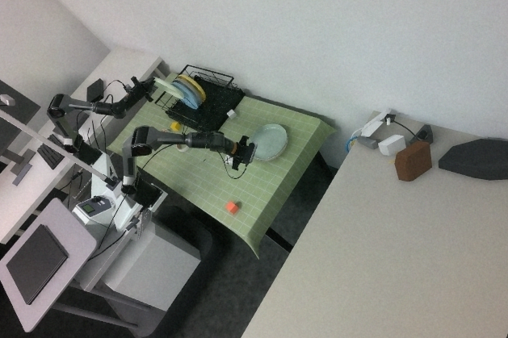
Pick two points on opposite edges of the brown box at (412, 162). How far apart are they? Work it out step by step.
Physical size ≈ 11.5 cm
Edge pixels: (396, 172), (430, 151)
Size in the image = sqrt((430 - 396)^2 + (172 - 151)^2) = 40 px
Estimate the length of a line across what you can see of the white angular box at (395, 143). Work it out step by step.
Physical size ≈ 8.9 cm
Edge pixels: (380, 151), (404, 139)
Size in the image = sqrt((404 - 380)^2 + (151 - 139)^2) = 27 px
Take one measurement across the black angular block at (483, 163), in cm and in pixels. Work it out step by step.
Physical size ≈ 12.1 cm
Edge pixels: (482, 178), (487, 138)
Size in the image = sqrt((487 - 482)^2 + (178 - 138)^2) = 40 px
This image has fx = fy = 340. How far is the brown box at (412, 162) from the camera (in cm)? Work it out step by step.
Distance from the camera = focal length * physical size / size in the image = 340 * 11.5 / 40 = 97.8 cm
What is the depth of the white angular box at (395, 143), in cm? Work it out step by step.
Distance from the camera = focal length * physical size / size in the image = 340 * 8.9 / 27 = 112.1 cm
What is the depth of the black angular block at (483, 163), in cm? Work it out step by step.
Distance from the camera = focal length * physical size / size in the image = 340 * 12.1 / 40 = 102.8 cm
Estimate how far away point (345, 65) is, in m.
1.149
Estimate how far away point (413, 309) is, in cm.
90.8
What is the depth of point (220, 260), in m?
2.018
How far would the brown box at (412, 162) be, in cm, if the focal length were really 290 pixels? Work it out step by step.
Distance from the camera = focal length * physical size / size in the image = 290 * 11.5 / 40 = 83.4 cm
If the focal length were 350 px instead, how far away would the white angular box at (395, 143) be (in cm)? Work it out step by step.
Distance from the camera = focal length * physical size / size in the image = 350 * 8.9 / 27 = 115.4 cm
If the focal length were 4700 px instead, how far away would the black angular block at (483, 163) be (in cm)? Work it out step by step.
Distance from the camera = focal length * physical size / size in the image = 4700 * 12.1 / 40 = 1421.8 cm
